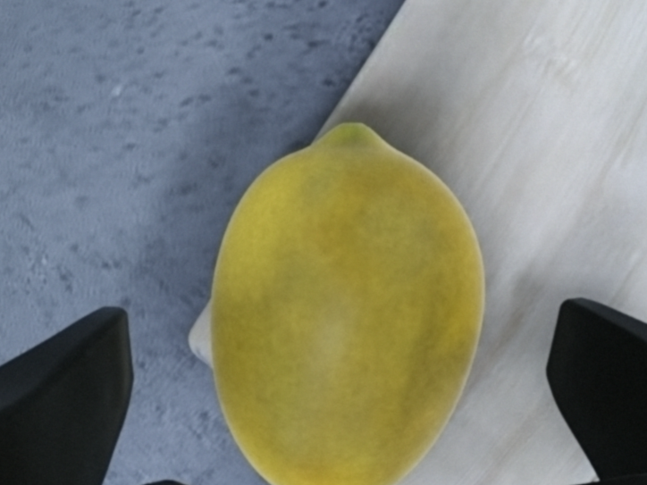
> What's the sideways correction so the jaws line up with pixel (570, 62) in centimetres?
right: 6.8
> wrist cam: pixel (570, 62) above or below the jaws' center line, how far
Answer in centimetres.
up: 5.9
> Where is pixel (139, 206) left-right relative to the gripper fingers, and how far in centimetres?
left: 6.8
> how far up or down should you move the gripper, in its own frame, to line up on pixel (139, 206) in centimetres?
up: 0.3
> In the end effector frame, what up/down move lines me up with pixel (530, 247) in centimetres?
up: 0.9
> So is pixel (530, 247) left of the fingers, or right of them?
right
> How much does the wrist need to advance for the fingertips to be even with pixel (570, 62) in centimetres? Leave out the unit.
4.7
